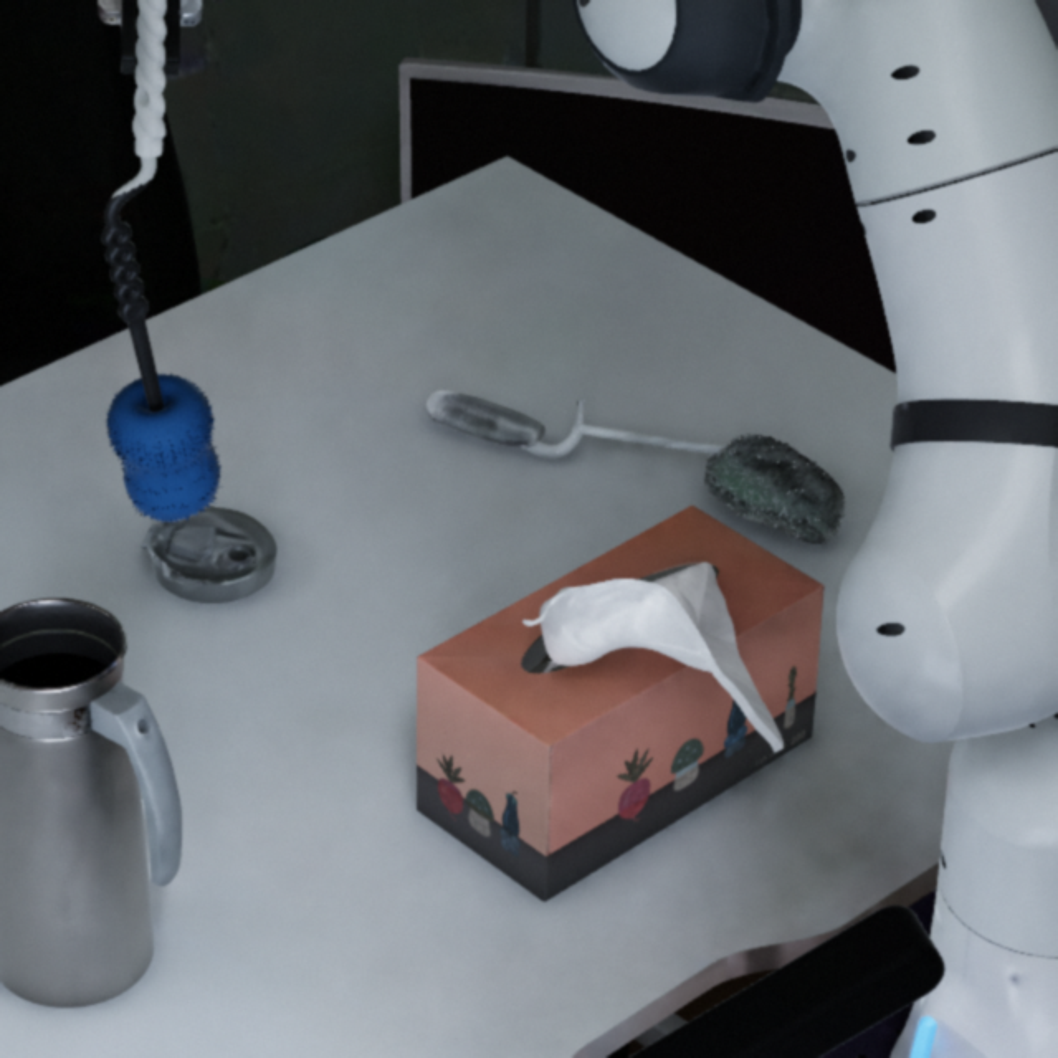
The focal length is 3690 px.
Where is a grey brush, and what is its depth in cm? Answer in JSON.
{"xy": [807, 500], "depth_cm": 248.8}
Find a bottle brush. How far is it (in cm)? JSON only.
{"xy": [185, 468], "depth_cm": 204.9}
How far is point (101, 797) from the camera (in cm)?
205.5
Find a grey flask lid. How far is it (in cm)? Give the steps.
Location: (189, 554)
Endpoints: (155, 575), (271, 535)
Size in pixels = sqrt((271 - 155)^2 + (575 - 535)^2) = 123 px
Real size: about 8.3 cm
Depth = focal length * real size / size in pixels = 3690 * 8.3 / 123 = 249.0 cm
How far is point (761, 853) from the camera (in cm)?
225.3
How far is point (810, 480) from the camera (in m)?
2.492
